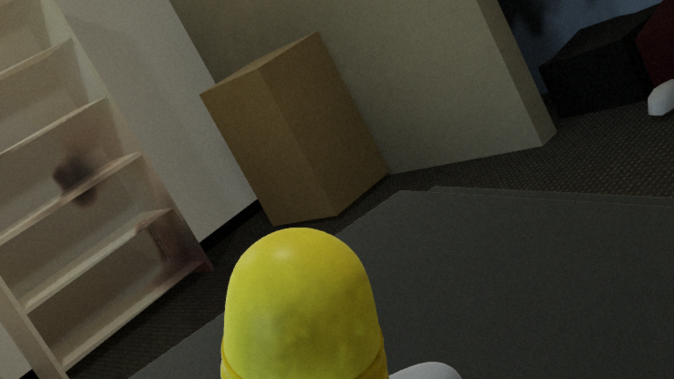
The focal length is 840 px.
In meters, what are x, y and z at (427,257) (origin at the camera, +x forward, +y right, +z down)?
(0.425, 0.046, 0.035)

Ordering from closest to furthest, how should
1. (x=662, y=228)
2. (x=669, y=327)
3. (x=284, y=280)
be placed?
(x=284, y=280)
(x=669, y=327)
(x=662, y=228)

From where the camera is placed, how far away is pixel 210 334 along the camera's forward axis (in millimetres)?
477

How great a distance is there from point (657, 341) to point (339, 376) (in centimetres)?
16.3

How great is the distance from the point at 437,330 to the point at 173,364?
177mm

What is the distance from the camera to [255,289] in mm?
143

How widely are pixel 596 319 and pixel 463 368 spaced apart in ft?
0.167

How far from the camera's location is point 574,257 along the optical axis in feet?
1.151

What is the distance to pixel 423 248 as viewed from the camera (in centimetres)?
43.9

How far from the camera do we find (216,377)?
1.366ft

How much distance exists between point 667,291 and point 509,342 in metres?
0.058

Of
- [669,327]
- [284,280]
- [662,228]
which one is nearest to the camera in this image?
[284,280]

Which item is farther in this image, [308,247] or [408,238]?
[408,238]

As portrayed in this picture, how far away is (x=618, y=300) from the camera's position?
30.6cm

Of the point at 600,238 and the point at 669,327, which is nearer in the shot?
the point at 669,327

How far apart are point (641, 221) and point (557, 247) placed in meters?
0.036

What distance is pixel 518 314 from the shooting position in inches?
13.02

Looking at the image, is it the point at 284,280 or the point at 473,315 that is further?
the point at 473,315

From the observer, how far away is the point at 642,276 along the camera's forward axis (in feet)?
1.024

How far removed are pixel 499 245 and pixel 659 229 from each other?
0.261 ft

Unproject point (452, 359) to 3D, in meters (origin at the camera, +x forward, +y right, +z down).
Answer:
(0.323, 0.044, 0.065)

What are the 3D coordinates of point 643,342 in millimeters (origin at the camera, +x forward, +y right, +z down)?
(276, 100, 50)

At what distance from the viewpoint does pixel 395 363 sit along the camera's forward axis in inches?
13.46
